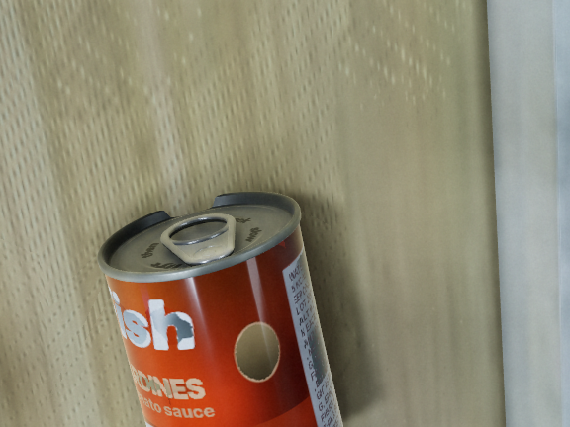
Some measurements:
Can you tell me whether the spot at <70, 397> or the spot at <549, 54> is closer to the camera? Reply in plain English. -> Of the spot at <70, 397> and the spot at <549, 54>, nearest the camera position is the spot at <549, 54>.
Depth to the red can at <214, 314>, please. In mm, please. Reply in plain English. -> The camera sees the red can at <214, 314> at a depth of 205 millimetres.
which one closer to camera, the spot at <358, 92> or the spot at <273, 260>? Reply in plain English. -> In the depth comparison of the spot at <358, 92> and the spot at <273, 260>, the closer one is the spot at <273, 260>.
